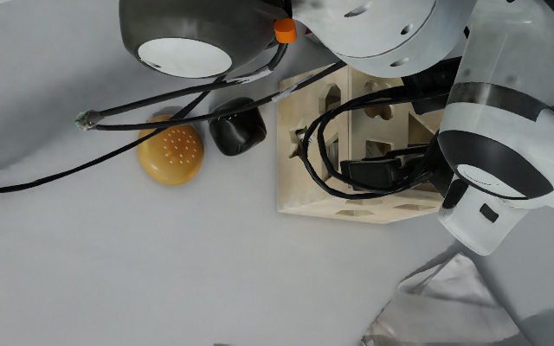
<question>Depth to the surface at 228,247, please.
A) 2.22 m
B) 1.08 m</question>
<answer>A</answer>
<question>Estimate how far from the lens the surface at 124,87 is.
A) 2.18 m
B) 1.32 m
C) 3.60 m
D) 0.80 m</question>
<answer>A</answer>
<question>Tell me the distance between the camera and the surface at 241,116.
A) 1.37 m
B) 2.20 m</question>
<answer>B</answer>
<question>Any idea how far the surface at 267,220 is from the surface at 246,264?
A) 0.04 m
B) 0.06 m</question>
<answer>B</answer>
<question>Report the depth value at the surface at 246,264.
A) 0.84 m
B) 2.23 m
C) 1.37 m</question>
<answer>B</answer>
